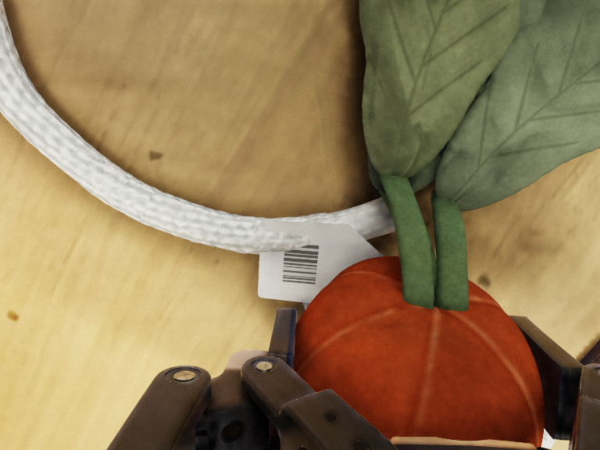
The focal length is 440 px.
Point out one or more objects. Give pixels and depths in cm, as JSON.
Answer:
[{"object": "white rope", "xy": [183, 219], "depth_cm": 15.6}]

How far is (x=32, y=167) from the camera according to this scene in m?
0.159

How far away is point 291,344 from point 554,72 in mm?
115

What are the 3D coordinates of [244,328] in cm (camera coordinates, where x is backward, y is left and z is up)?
(-19.0, 2.4, -4.5)

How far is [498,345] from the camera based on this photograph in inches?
4.71

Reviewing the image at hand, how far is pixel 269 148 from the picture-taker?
6.39 inches

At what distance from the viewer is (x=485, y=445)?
8.9 centimetres

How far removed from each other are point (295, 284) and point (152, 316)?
0.212ft

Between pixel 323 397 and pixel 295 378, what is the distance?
0.050 feet

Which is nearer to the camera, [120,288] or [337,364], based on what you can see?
[337,364]

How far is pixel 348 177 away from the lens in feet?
0.552

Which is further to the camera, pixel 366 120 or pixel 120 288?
pixel 120 288

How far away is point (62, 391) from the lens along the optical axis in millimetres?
196

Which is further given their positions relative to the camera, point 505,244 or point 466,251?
point 505,244

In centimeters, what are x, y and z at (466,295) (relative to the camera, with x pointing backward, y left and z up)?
(-12.8, -4.8, -2.1)

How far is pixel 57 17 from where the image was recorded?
14.2 centimetres

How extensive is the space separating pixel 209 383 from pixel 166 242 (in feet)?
0.265

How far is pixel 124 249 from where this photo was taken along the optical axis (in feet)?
0.568
